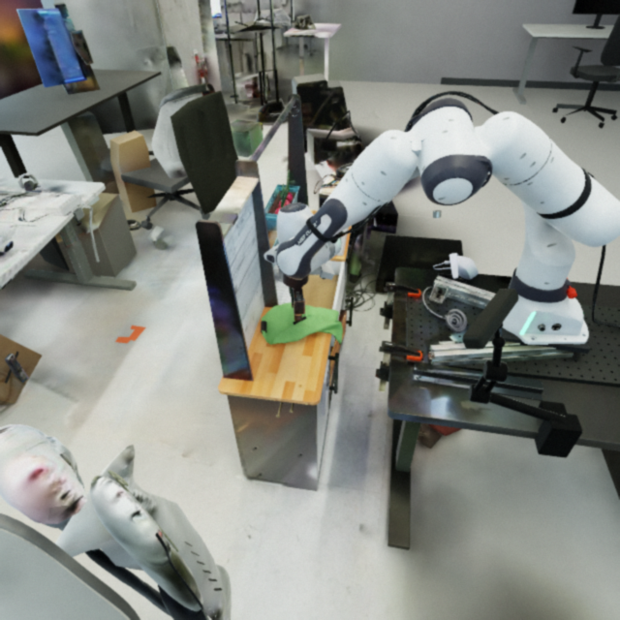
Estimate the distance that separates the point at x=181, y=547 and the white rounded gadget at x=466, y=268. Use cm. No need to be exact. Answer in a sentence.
The point at x=181, y=547 and the white rounded gadget at x=466, y=268 sit about 107 cm from each other.
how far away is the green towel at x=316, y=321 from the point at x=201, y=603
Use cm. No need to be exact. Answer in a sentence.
The direct distance between the point at x=201, y=603 and the green towel at x=316, y=321 works out to 87 cm.
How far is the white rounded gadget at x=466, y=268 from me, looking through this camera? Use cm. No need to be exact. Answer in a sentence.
In this image, the depth of the white rounded gadget at x=466, y=268 is roughly 136 cm.
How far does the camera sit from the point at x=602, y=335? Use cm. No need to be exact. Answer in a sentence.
From where the picture was taken, the point at x=602, y=335 is about 119 cm away.
